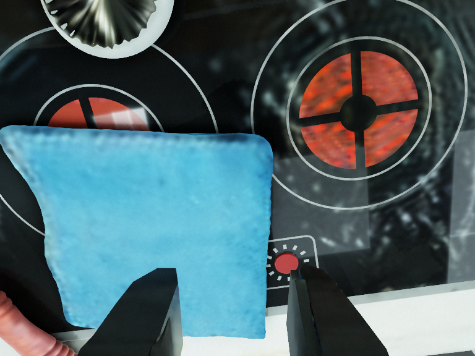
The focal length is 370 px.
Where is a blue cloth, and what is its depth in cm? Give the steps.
Pixel: (99, 246)
Edges: (45, 228), (268, 236)
Span in pixels = √((268 − 45)² + (236 − 228)²) = 223 px
Actual span ≈ 10.5 cm
Depth = focal length × actual span ÷ span in pixels = 370 × 10.5 ÷ 223 = 17.4 cm
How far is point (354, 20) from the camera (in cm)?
14.3
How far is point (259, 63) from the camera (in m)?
0.150
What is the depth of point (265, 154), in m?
0.157
